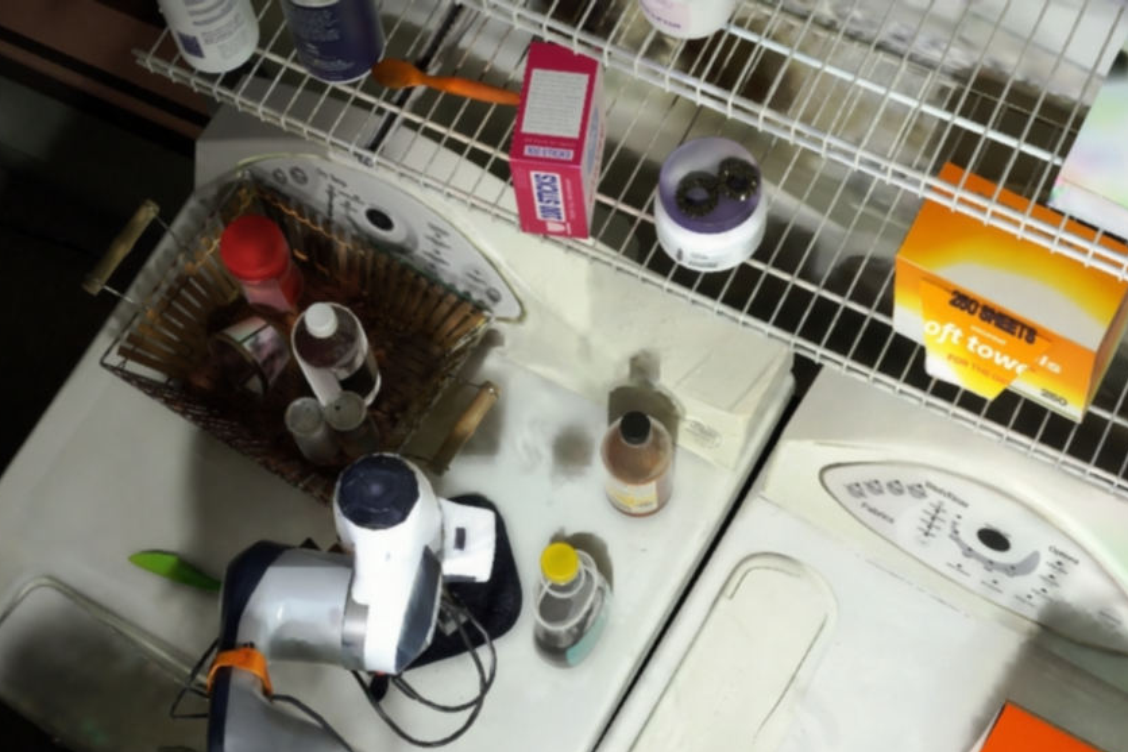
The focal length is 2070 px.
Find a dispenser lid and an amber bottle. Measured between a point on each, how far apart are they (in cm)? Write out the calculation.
Dispenser lid: pixel (746, 673), depth ≈ 203.4 cm
Amber bottle: pixel (652, 486), depth ≈ 202.2 cm
Gap in the image plane ≈ 20.6 cm
Depth gap = 203.4 − 202.2 = 1.2 cm
Distance = √(gap in the image plane² + depth gap²) = √(20.6² + 1.2²) = 20.6 cm
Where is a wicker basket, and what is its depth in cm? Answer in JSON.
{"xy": [323, 470], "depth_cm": 215.0}
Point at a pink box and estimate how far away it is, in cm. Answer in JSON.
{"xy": [564, 139], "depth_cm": 176.2}
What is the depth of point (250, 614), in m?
1.688
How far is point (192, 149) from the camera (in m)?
3.158
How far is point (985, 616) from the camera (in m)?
2.047
